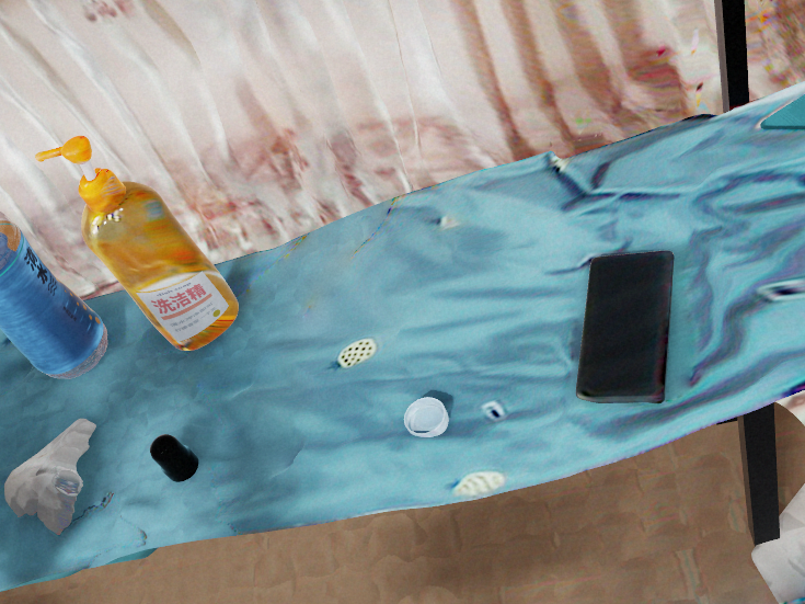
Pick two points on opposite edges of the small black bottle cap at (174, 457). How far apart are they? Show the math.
Real size: about 5.2 cm
Edges: (155, 438), (192, 475)
Size in pixels = sqrt((192 - 155)^2 + (475 - 438)^2) = 52 px
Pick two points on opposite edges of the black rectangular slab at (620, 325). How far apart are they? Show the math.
Real size: about 7.8 cm
Edges: (584, 323), (670, 329)
Size in pixels = sqrt((670 - 584)^2 + (329 - 323)^2) = 86 px
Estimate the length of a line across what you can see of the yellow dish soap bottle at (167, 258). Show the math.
Real size: about 8.2 cm
Edges: (126, 290), (192, 239)
Size in pixels = sqrt((192 - 126)^2 + (290 - 239)^2) = 83 px
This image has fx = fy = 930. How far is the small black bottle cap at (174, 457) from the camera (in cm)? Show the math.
Depth = focal length * real size / size in pixels = 930 * 5.2 / 52 = 93.0 cm
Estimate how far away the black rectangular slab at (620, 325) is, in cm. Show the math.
Depth = focal length * real size / size in pixels = 930 * 7.8 / 86 = 84.3 cm
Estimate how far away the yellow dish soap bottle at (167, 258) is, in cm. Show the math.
Depth = focal length * real size / size in pixels = 930 * 8.2 / 83 = 91.9 cm
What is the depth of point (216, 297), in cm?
97.3
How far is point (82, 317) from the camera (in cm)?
100.9
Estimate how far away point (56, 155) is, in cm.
82.8
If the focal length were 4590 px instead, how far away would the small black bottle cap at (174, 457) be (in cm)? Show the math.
Depth = focal length * real size / size in pixels = 4590 * 5.2 / 52 = 459.0 cm
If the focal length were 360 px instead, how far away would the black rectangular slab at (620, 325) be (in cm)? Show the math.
Depth = focal length * real size / size in pixels = 360 * 7.8 / 86 = 32.7 cm
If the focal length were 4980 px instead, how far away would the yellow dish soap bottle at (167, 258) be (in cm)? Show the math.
Depth = focal length * real size / size in pixels = 4980 * 8.2 / 83 = 492.0 cm
